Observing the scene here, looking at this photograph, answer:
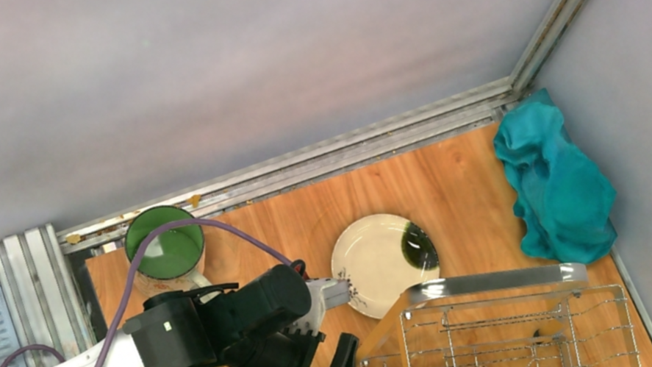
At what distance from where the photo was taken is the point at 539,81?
179.6cm

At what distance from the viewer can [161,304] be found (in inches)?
44.19

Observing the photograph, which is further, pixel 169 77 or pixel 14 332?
pixel 14 332

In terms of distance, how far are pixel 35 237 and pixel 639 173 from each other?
823 mm

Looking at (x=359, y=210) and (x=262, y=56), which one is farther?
(x=359, y=210)

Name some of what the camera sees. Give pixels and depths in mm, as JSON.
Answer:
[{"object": "silver metal dish rack", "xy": [440, 289], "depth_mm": 1216}, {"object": "teal cloth", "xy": [545, 200], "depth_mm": 1614}]

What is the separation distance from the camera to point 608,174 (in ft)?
5.49

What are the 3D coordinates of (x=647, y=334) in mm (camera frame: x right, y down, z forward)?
(459, 215, 1683)

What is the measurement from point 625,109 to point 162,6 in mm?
681

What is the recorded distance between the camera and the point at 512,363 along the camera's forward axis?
1624mm

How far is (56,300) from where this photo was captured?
1589 mm

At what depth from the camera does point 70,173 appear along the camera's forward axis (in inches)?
59.16

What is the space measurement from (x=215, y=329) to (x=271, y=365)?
86 millimetres

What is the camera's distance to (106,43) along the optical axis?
121.3cm

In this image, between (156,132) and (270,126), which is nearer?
(156,132)

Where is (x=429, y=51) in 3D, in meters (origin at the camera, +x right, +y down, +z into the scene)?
(0.141, -0.179, 1.604)

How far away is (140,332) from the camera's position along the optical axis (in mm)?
1114

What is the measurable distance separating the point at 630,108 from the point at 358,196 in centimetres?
39.4
